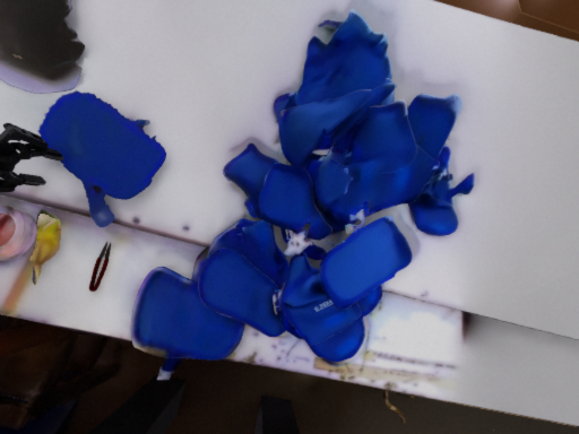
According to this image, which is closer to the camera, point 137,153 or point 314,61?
point 137,153

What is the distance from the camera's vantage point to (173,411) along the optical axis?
3.567ft

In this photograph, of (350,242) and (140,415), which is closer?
(350,242)

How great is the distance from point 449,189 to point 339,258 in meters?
0.377

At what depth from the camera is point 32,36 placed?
649mm

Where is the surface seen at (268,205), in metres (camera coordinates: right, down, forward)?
(-0.046, -0.026, 0.564)

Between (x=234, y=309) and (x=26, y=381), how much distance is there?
0.759 meters

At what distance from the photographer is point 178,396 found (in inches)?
43.52

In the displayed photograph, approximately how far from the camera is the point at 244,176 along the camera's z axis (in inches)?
24.30

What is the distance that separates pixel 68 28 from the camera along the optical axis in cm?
65.1

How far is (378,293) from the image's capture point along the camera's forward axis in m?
0.602

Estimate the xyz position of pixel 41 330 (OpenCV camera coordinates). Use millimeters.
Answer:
(-687, 314, 715)

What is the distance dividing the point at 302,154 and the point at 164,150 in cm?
32.6

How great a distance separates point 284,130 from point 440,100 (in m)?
0.469

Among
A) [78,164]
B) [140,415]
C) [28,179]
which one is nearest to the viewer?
[28,179]

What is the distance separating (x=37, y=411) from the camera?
75.9 centimetres

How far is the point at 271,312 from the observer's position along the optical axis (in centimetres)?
54.7
